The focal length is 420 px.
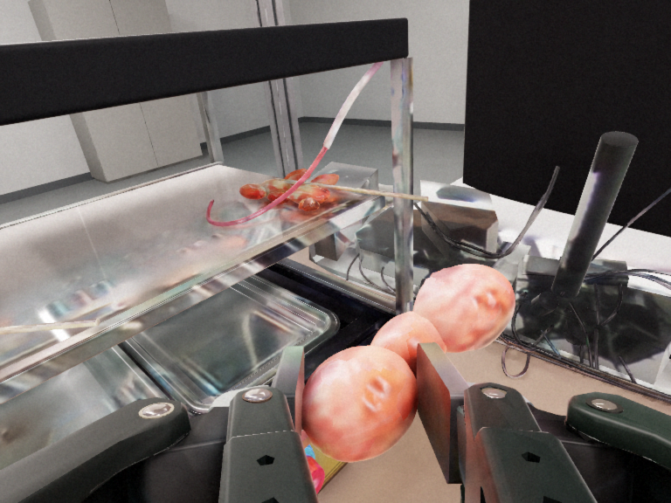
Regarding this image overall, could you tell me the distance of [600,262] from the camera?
0.660 m

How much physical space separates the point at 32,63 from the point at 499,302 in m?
0.208

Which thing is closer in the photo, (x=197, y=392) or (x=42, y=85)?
(x=42, y=85)

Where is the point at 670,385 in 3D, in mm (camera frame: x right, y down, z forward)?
(421, 169, 525)

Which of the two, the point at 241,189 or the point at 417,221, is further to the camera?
the point at 417,221

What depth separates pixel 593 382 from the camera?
527 mm

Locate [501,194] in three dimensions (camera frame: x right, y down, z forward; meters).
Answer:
(0.284, -0.098, 0.714)

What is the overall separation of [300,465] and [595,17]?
66.2 centimetres

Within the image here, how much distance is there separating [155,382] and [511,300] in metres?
0.403

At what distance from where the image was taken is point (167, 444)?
7.5 cm

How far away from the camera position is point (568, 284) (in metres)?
0.593

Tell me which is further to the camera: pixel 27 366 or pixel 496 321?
pixel 27 366

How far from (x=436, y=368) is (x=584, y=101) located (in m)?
0.606

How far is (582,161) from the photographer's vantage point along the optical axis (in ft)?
1.970

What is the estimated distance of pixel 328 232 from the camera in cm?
37.2

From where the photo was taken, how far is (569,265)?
0.574 metres

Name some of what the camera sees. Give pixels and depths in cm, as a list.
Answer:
- food skewer (313,189): 40.9 cm
- meat skewer (380,383): 11.4 cm

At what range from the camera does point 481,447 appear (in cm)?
6.2
